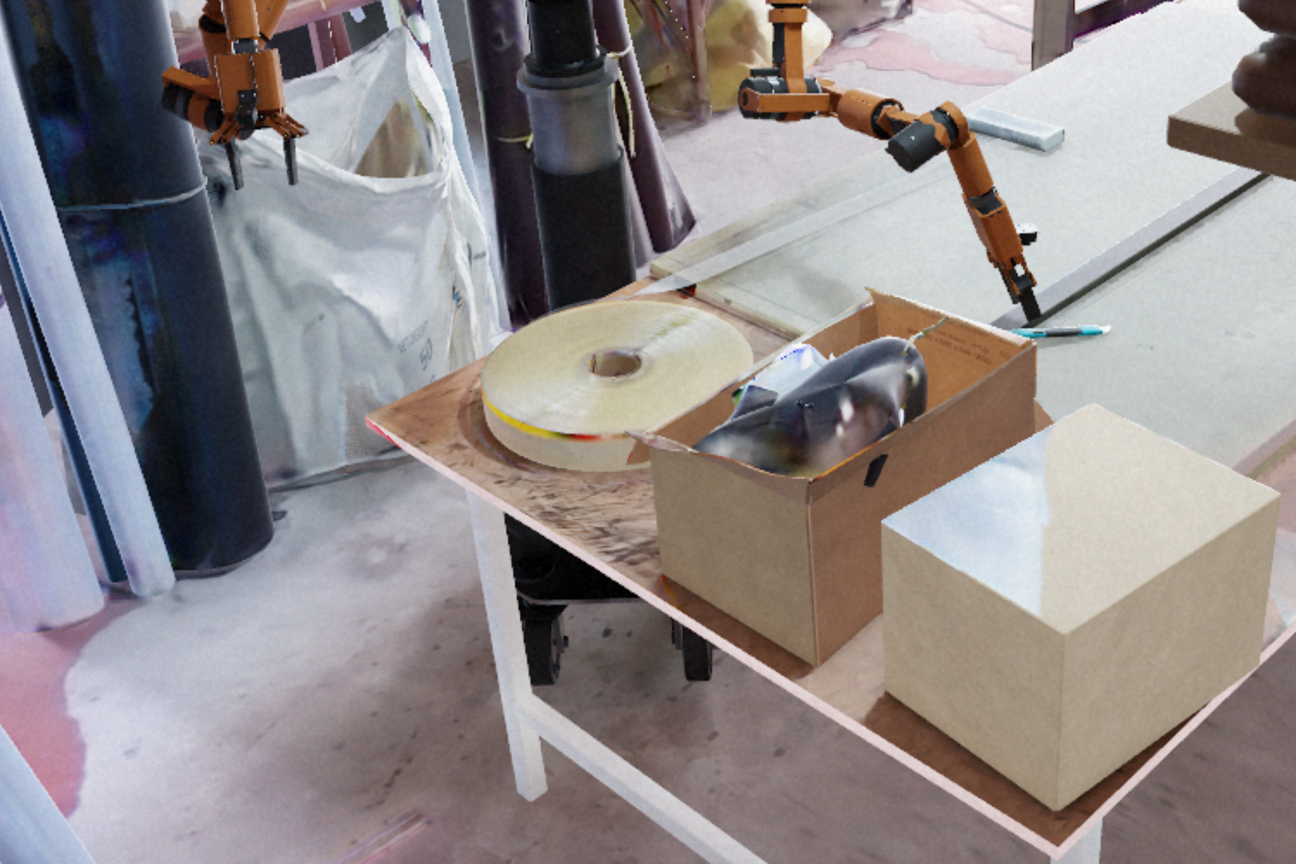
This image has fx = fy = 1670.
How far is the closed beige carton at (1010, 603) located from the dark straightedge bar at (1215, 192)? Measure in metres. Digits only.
1.39
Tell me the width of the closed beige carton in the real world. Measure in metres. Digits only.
0.42
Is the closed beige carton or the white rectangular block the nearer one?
closed beige carton
